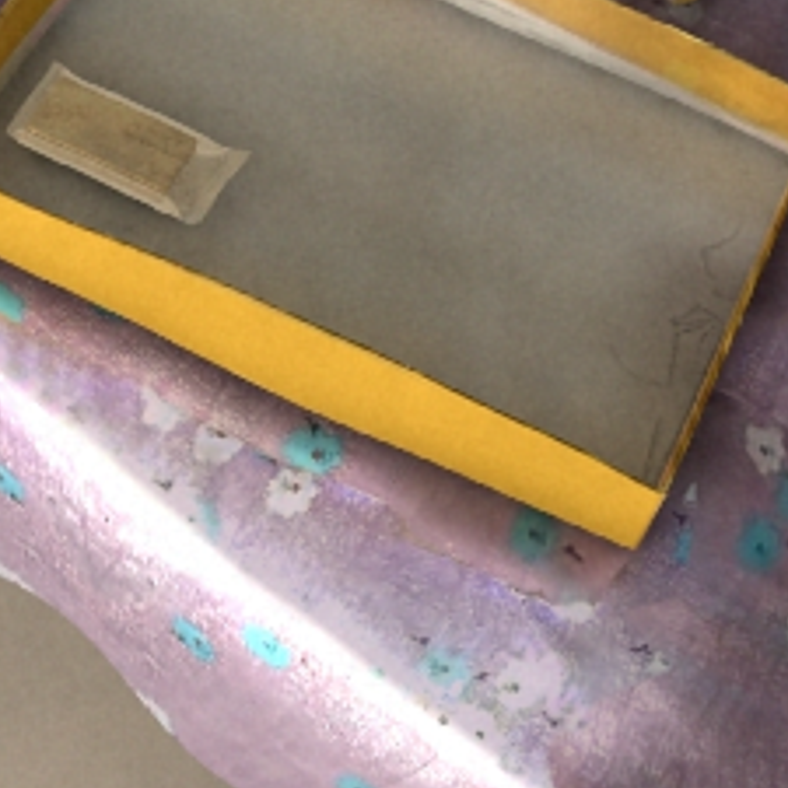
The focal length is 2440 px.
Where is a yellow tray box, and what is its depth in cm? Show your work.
Location: (558, 306)
Edges: (8, 0), (738, 329)
Span in pixels = √((738 - 8)² + (329 - 0)²) = 801 px
Real span ≈ 33.1 cm
Distance from the camera = focal length × real span / span in pixels = 2440 × 33.1 / 801 = 100.8 cm
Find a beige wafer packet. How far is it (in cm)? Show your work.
Location: (82, 131)
Edges: (26, 98), (221, 189)
Span in pixels = √((221 - 26)² + (189 - 98)²) = 215 px
Real span ≈ 8.9 cm
Distance from the camera = focal length × real span / span in pixels = 2440 × 8.9 / 215 = 101.0 cm
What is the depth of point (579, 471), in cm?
91.5
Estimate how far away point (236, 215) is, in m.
0.994
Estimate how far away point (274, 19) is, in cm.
105.6
